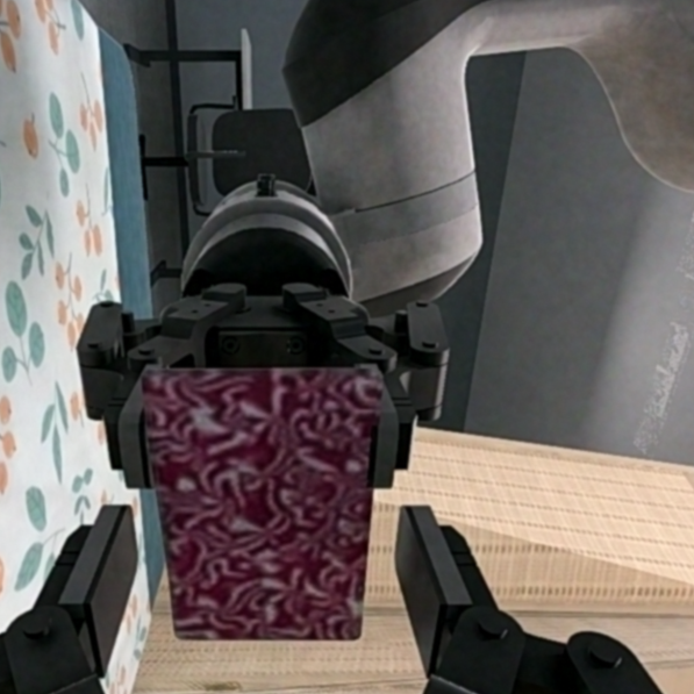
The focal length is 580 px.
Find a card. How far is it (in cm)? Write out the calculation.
Pixel: (247, 488)
Endpoints: (157, 504), (373, 504)
Apparent size = 373 − 157 = 216 px
Physical size ≈ 5.7 cm
Depth = focal length × physical size / apparent size = 580 × 5.7 / 216 = 15.3 cm
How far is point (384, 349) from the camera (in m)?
0.18
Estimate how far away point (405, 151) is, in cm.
31.5
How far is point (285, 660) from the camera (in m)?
0.84
